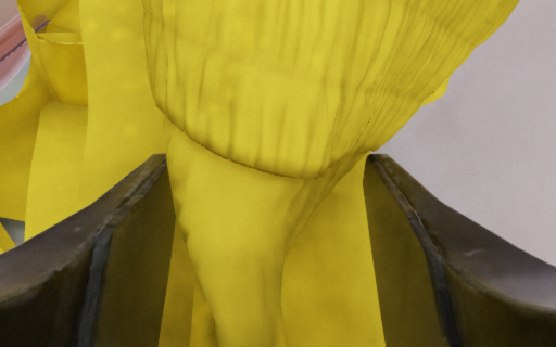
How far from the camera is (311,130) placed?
0.108 meters

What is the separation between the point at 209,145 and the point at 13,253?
38mm

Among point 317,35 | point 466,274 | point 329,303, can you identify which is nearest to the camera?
point 466,274

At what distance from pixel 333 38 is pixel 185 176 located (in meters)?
0.039

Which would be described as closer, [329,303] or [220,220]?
[220,220]

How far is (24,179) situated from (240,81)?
29.6 centimetres

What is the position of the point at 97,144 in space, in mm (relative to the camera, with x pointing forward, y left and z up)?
(187, 57, 9)

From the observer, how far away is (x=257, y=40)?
107 millimetres

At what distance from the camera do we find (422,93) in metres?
0.146

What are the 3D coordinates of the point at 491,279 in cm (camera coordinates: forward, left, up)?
(7.8, -2.8, -1.4)

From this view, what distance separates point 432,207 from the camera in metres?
0.109

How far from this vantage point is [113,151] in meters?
0.186

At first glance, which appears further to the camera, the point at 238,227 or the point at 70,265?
the point at 238,227

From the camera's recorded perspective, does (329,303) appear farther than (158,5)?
Yes

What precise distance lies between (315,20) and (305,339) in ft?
0.320

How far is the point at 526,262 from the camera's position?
85 mm

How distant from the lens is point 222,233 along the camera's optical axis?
110 mm

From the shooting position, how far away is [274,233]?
0.116m

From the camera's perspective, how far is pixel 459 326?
0.082 m

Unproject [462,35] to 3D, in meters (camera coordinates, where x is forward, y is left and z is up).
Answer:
(0.137, -0.042, 0.032)

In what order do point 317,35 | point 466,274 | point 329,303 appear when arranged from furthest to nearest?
1. point 329,303
2. point 317,35
3. point 466,274

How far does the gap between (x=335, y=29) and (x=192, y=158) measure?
36 millimetres

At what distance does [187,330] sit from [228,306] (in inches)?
2.34
